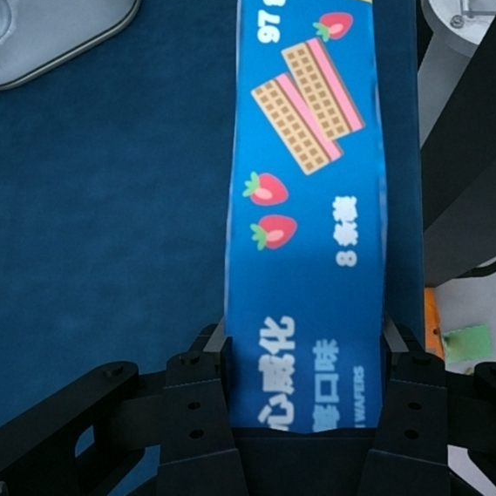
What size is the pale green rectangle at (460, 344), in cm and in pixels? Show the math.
Real size ≈ 10.3 cm
Opposite edges: (443, 348), (489, 339)
Size in pixels = √((489 - 443)² + (348 - 339)²) = 47 px
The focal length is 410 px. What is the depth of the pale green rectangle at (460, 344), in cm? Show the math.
Depth = focal length · real size / size in pixels = 410 · 10.3 / 47 = 89.9 cm
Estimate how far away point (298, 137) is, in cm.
14.3
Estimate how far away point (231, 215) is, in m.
0.14
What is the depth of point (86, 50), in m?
0.27
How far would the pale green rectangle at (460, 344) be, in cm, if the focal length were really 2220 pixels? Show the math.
Depth = focal length · real size / size in pixels = 2220 · 10.3 / 47 = 486.5 cm
